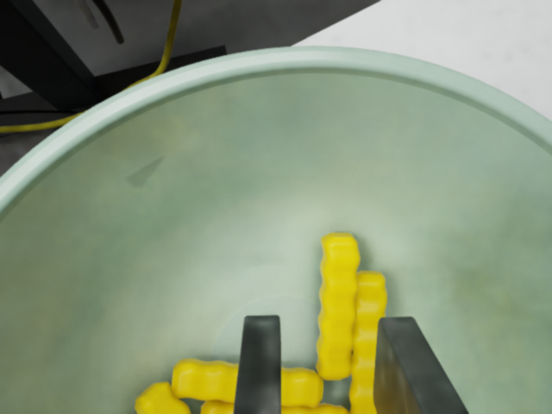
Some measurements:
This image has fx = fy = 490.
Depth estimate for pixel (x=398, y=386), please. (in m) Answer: 0.09
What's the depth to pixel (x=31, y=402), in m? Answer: 0.12
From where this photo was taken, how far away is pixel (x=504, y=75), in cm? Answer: 19
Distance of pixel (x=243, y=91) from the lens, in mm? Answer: 101
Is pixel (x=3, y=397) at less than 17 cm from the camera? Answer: Yep
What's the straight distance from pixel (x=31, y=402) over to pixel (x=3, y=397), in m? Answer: 0.01
